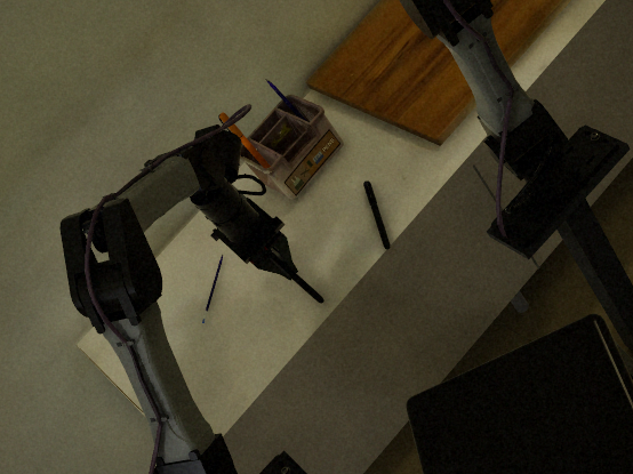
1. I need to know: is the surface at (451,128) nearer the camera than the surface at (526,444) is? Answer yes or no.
no
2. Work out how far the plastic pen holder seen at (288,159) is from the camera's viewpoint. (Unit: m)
It's 1.82 m away.
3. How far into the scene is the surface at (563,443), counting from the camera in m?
Maybe 1.32 m.
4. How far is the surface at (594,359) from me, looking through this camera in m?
Close to 1.37 m.
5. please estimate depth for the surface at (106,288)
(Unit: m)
I'd estimate 1.31 m.
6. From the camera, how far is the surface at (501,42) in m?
Around 1.78 m.
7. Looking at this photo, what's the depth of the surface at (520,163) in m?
1.49 m from the camera.
